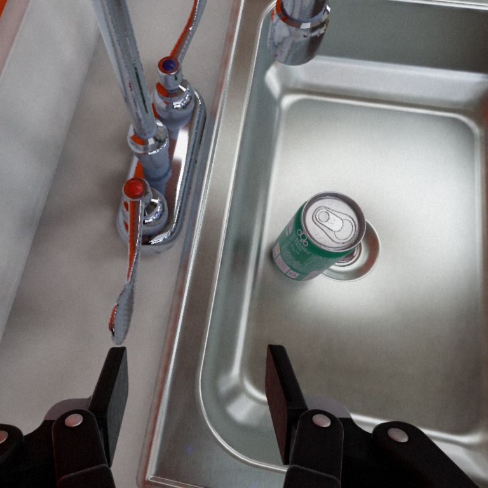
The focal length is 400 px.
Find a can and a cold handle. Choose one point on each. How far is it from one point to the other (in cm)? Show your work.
Can: at (330, 235), depth ≈ 33.3 cm
Cold handle: at (168, 88), depth ≈ 31.5 cm
Offset across the image ≈ 17.5 cm
Depth offset = 33.3 - 31.5 = 1.8 cm
Distance = √(offset across the image² + depth offset²) = √(17.5² + 1.8²) = 17.6 cm
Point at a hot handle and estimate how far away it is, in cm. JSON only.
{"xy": [140, 206], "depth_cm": 27.0}
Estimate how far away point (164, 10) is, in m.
0.401
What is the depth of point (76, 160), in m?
0.356
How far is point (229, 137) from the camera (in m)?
0.354
